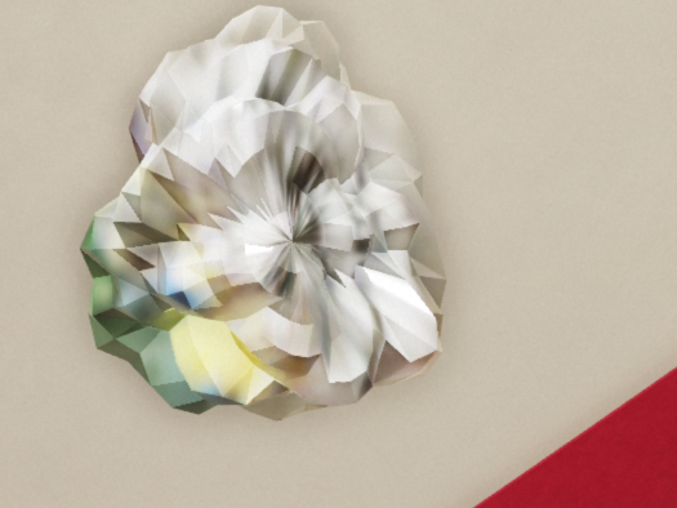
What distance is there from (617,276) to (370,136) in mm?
47

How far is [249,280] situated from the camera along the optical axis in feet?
0.752

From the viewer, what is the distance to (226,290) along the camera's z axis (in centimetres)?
23.1

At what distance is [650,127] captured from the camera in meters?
0.270

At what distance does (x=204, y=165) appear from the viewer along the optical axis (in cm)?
22.8

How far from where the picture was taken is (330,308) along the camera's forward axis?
0.237m

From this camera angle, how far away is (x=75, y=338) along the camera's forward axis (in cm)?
25.4

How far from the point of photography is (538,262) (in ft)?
0.881

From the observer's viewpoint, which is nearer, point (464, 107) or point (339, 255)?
point (339, 255)

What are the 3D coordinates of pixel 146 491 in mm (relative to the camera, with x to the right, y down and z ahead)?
(-28, 35, 260)

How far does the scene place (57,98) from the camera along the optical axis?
248mm

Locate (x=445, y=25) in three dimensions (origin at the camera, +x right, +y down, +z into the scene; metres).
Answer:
(0.016, -0.034, 0.260)

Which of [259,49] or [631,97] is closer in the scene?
[259,49]

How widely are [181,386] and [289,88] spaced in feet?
0.151

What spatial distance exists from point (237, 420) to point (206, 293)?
35 mm

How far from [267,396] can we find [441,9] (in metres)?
0.062
